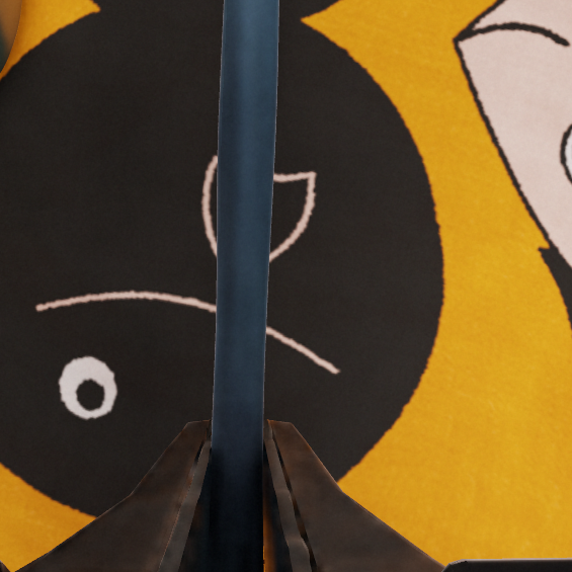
Tell me the distance between the spot at (15, 139) and the spot at (514, 29).
A) 6.6 centimetres B) 3.3 centimetres C) 13.3 centimetres D) 27.0 centimetres
Answer:
C)
is the spot at (496, 64) nearer to camera compared to the spot at (241, 118)
A) Yes B) No
Answer:
B)
How far apart, point to point, are the spot at (421, 72) and the spot at (496, 64)?
A) 5.2 centimetres B) 3.2 centimetres C) 8.3 centimetres D) 2.0 centimetres
Answer:
D)
